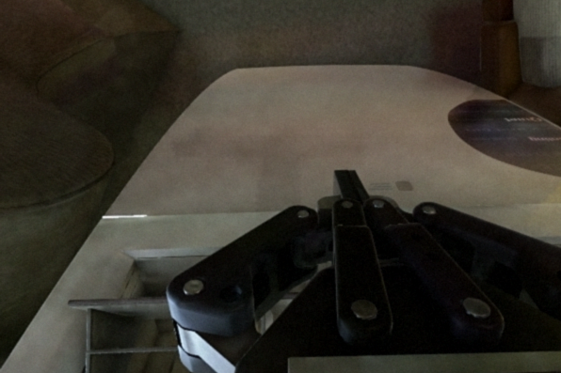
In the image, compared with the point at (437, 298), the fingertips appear higher.
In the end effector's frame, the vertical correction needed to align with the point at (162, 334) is 5 in down.
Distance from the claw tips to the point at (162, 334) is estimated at 7 in.
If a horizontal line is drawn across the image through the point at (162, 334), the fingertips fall above it.
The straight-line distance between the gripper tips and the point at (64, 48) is 16 in.
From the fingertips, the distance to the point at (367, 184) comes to 4 in.
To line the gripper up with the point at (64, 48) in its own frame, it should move 12 in left and 3 in up.
